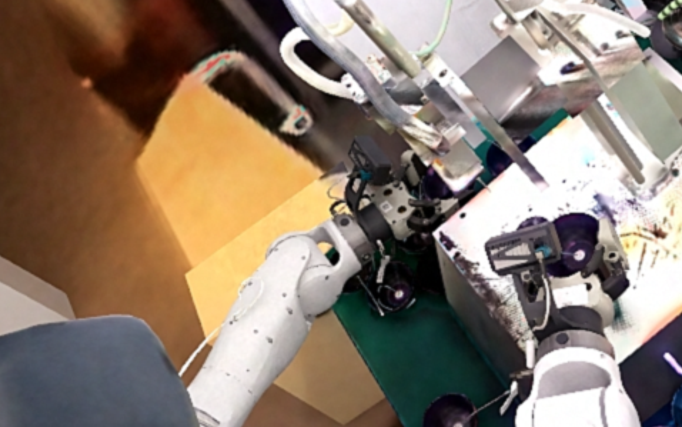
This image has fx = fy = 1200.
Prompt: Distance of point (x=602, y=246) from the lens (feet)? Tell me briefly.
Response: Along the camera's viewing axis, point (x=602, y=246) is 4 feet out.

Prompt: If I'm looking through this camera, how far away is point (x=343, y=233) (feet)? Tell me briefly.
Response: Point (x=343, y=233) has a depth from the camera of 5 feet.

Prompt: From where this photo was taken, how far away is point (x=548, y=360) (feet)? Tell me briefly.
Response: Point (x=548, y=360) lies at roughly 4 feet from the camera.

